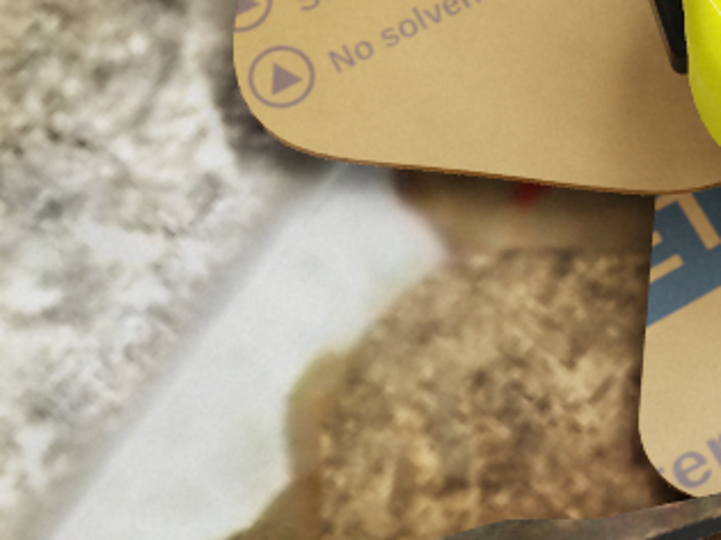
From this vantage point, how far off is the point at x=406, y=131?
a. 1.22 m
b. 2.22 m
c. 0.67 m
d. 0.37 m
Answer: a.
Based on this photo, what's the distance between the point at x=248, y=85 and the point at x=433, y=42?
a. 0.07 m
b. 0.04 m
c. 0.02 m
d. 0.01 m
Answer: b.
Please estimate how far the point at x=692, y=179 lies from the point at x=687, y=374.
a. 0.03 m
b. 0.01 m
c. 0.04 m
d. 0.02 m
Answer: c.
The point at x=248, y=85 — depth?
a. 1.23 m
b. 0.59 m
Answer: a.
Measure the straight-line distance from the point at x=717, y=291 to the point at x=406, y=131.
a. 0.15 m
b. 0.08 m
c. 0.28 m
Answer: b.
